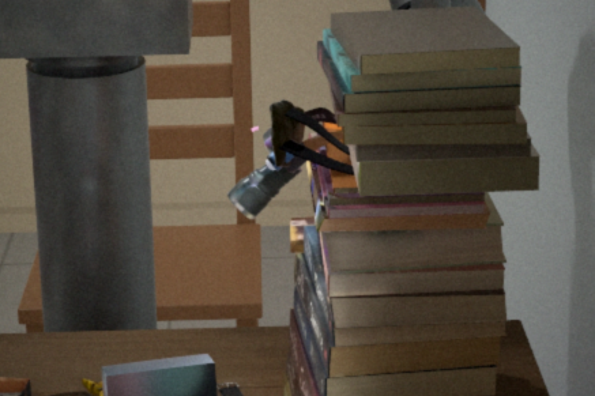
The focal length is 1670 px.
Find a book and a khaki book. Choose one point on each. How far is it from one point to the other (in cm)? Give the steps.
Book: pixel (380, 310), depth ≈ 150.9 cm
Khaki book: pixel (420, 51), depth ≈ 143.6 cm
Offset across the image ≈ 23.2 cm
Depth offset = 150.9 - 143.6 = 7.3 cm
Straight-line distance = sqrt(offset across the image^2 + depth offset^2) = sqrt(23.2^2 + 7.3^2) = 24.3 cm
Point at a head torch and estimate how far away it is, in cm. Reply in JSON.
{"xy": [252, 193], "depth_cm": 159.1}
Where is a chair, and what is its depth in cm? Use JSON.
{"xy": [200, 139], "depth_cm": 319.3}
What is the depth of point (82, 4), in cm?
209.2
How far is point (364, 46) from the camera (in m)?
1.455
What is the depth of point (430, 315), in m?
1.510
